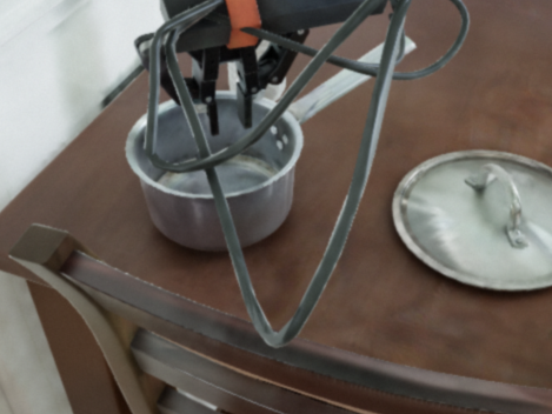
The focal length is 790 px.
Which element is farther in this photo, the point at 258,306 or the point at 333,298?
the point at 333,298

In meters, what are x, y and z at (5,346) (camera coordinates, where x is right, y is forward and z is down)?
(-0.284, 0.852, 0.147)

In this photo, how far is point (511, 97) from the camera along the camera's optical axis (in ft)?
2.912

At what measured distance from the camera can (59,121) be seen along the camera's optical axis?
0.838 metres

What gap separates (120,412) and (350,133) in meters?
0.402

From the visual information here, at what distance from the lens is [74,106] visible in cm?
85.6

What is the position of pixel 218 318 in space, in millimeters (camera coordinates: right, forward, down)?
(-31, 430, 60)

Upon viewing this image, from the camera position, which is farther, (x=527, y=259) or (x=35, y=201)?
(x=35, y=201)

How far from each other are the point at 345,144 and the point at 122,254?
0.857ft

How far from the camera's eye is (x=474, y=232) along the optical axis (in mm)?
710

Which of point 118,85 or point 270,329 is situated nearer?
point 270,329

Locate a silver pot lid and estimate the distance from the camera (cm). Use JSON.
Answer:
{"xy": [513, 199], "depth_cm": 68.8}

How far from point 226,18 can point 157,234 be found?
0.300 m

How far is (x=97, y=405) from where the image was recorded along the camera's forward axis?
0.907 m

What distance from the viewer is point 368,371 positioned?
40.2 centimetres

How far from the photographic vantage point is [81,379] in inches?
34.67

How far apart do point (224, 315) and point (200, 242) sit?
0.269m

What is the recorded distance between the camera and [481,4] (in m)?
1.050
